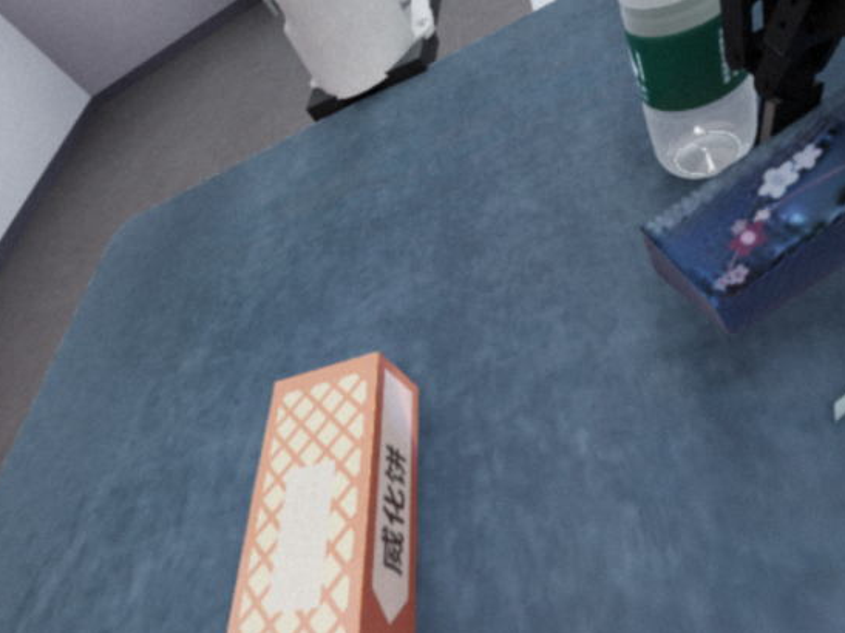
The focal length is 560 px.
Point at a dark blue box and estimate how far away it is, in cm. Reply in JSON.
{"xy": [813, 230], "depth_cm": 20.8}
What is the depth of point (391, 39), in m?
0.654
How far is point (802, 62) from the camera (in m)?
0.224
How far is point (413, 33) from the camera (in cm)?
66.5
